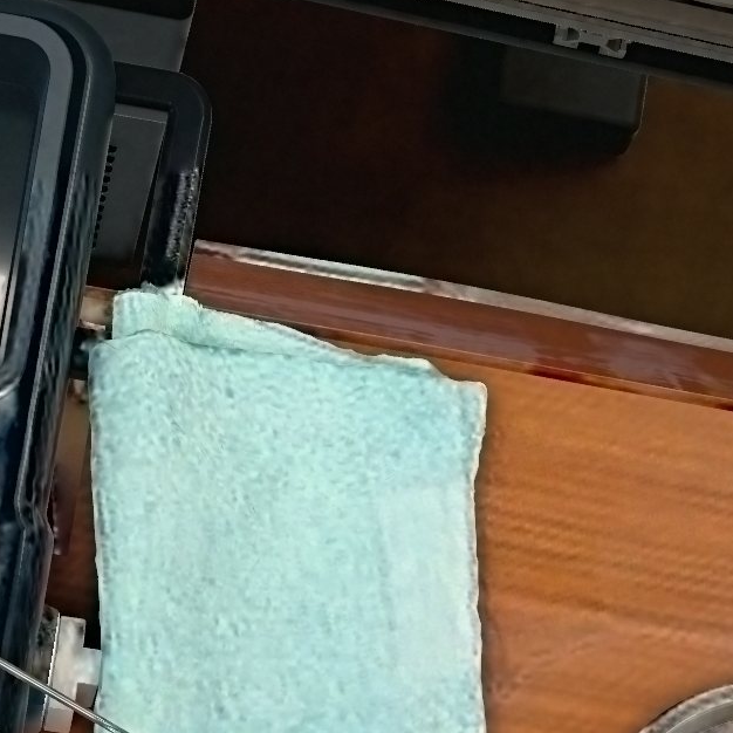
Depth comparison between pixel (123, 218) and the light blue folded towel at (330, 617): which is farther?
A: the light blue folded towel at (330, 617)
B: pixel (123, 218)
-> B
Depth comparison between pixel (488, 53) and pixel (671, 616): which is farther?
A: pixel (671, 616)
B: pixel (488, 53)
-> B
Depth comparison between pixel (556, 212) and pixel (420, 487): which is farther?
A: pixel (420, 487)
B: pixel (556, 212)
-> B
